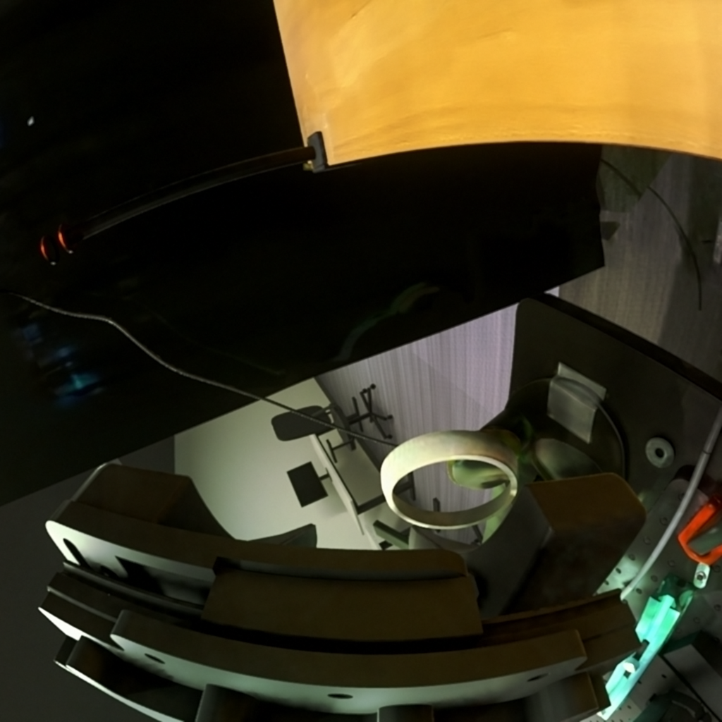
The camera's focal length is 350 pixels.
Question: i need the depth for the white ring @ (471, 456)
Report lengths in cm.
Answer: 18.6 cm.

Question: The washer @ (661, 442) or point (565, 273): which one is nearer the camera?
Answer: The washer @ (661, 442).

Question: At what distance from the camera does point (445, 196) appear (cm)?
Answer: 62.3 cm.

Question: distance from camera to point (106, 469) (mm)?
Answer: 46 mm.

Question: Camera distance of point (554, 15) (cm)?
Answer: 8.8 cm.

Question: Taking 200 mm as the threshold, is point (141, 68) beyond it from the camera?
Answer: Yep.

